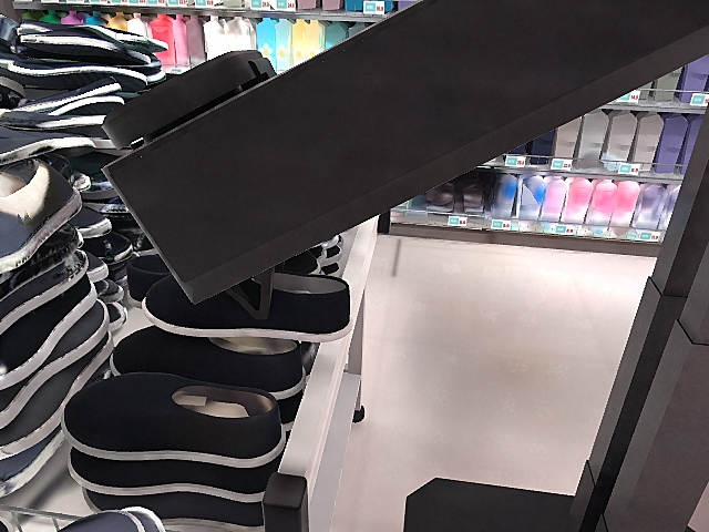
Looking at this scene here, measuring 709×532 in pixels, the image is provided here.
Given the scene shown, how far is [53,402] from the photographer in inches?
26.94

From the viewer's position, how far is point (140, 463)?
584mm

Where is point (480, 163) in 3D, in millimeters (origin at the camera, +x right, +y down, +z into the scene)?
(65, -53, 281)

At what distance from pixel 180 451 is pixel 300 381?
16.1 centimetres

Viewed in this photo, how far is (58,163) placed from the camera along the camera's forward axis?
2.854ft

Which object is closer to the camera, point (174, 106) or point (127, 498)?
point (174, 106)

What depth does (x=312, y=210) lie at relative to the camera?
264 millimetres

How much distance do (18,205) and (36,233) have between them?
37 millimetres

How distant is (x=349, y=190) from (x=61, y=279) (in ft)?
1.818

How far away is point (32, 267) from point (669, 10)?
65.6 centimetres

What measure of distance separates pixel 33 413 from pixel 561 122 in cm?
67.2

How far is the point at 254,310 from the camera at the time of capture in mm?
613

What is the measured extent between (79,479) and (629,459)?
2.139 feet

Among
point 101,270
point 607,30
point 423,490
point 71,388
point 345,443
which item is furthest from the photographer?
point 345,443

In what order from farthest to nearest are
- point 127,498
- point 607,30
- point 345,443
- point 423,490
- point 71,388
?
point 345,443, point 423,490, point 71,388, point 127,498, point 607,30

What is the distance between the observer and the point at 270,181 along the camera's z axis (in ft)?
0.845

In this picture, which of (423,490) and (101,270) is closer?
(101,270)

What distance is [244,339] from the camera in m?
0.692

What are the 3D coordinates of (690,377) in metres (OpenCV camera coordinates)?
(0.353, 0.117, 0.574)

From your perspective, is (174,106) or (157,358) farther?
(157,358)

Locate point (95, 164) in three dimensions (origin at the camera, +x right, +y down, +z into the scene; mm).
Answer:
(-457, -179, 967)

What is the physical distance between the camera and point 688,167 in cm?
60.2

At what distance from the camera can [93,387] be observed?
23.62 inches
